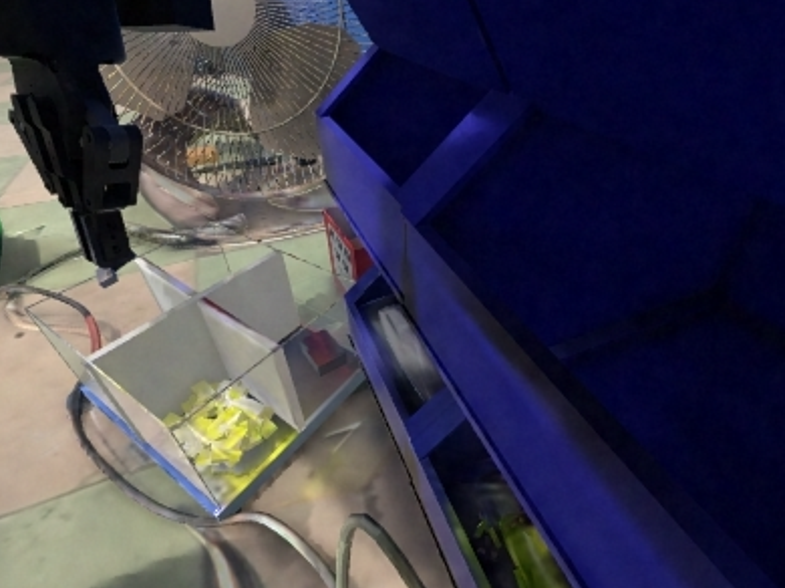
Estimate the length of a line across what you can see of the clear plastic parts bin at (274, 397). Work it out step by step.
Physical size ≈ 18.8 cm
Edge pixels: (116, 424), (284, 251)
Size in the image = sqrt((284 - 116)^2 + (424 - 251)^2) = 241 px
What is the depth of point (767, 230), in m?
0.213
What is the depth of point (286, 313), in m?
0.391
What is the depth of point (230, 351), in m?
0.318
